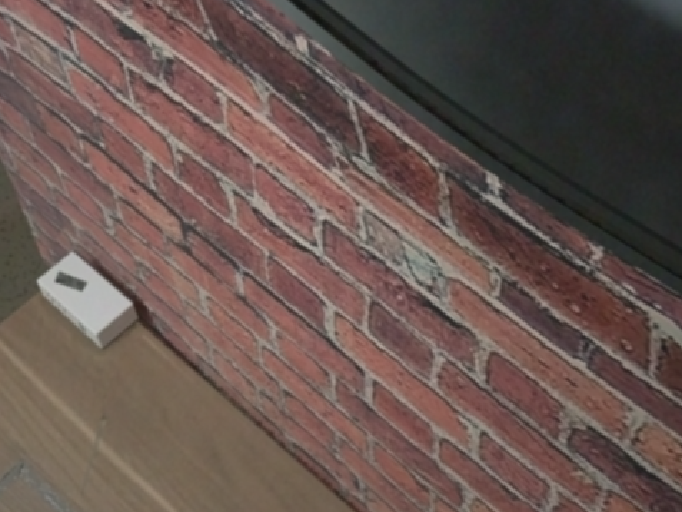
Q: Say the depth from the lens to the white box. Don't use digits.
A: Six feet.
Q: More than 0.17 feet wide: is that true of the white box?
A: Yep.
